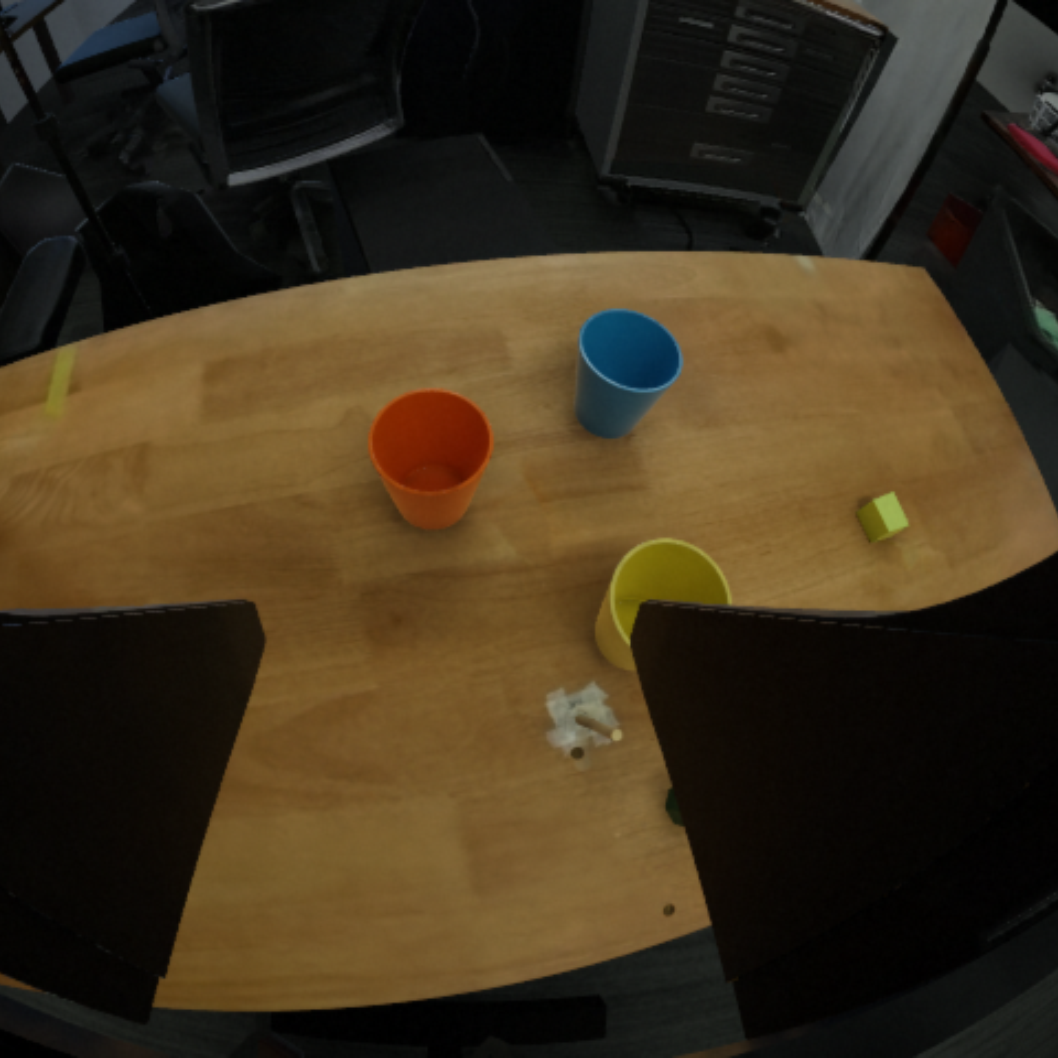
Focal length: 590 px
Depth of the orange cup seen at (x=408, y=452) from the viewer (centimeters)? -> 42.0 centimeters
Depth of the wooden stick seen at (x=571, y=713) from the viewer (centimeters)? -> 37.1 centimeters
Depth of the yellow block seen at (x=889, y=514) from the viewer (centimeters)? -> 40.9 centimeters
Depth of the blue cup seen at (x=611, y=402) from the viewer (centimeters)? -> 39.9 centimeters
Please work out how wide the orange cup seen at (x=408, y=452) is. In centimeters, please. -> 7.7 centimeters
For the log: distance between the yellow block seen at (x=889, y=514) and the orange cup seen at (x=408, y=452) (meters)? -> 0.406 meters
